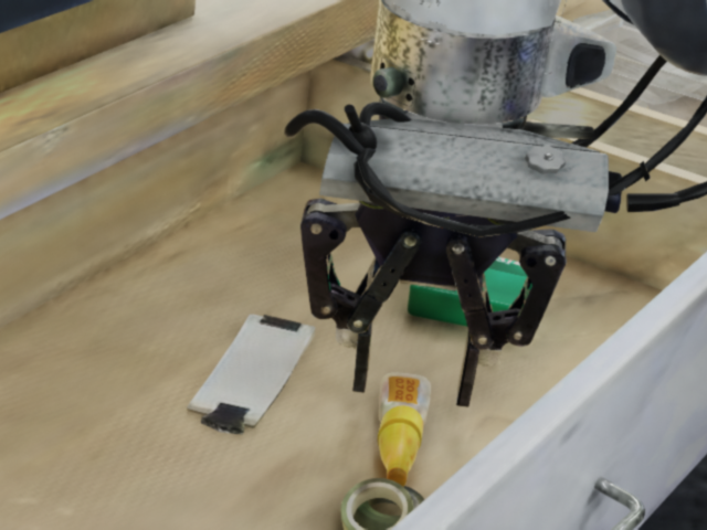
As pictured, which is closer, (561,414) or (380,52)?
(561,414)

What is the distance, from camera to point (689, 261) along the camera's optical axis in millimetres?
1255

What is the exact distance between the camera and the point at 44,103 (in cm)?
104.5

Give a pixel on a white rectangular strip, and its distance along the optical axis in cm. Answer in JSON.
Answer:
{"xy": [245, 391], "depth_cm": 109.8}

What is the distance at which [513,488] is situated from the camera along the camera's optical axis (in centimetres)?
88.6

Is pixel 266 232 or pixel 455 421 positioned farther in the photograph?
pixel 266 232

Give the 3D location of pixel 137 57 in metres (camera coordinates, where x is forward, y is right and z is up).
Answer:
(1.116, -0.121, 0.116)

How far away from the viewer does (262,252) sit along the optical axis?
125.7 centimetres

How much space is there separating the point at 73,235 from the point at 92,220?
1.8cm

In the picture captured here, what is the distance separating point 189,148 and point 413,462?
313 millimetres

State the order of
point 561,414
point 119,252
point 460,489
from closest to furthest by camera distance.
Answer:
point 460,489 < point 561,414 < point 119,252

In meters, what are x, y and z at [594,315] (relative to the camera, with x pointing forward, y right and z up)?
(1.231, 0.149, -0.031)

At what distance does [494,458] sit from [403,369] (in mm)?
269

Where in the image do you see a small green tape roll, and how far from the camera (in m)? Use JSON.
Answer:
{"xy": [398, 491], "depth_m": 0.988}

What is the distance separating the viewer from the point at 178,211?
1.266 m

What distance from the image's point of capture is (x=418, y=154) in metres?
0.929

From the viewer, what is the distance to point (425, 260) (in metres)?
1.039

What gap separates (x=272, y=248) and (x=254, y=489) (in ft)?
0.902

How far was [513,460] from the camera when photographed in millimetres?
879
